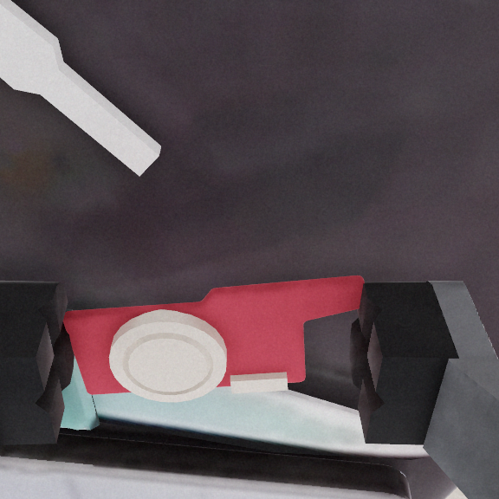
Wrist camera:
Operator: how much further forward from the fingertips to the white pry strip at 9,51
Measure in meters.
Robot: About 0.016 meters along the axis.
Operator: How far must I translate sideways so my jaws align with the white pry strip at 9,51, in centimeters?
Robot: Approximately 2.9 centimeters left.
